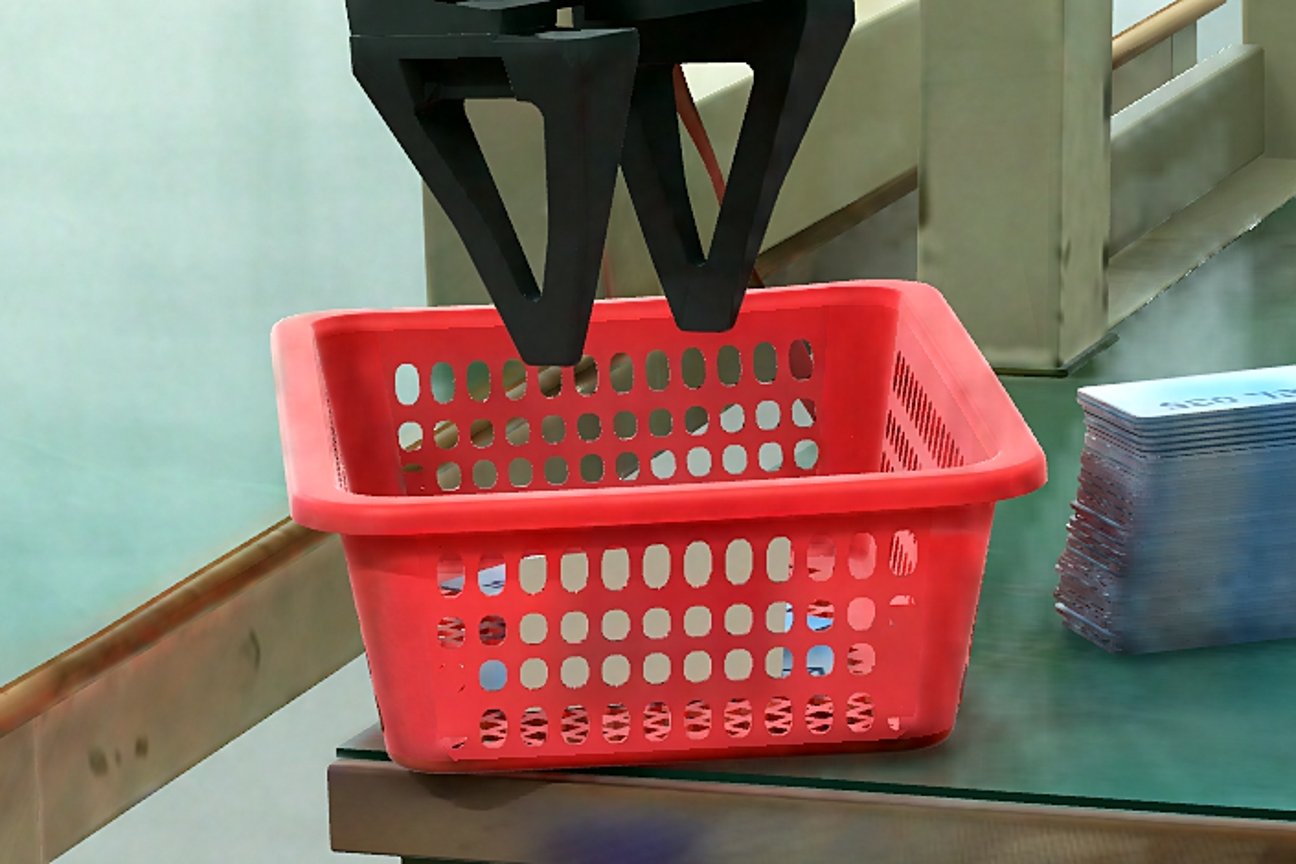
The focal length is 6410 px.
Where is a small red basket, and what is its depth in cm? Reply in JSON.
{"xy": [912, 420], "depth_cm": 145.3}
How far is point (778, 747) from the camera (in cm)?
133.2
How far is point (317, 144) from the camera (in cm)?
215.3
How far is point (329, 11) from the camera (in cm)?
245.5
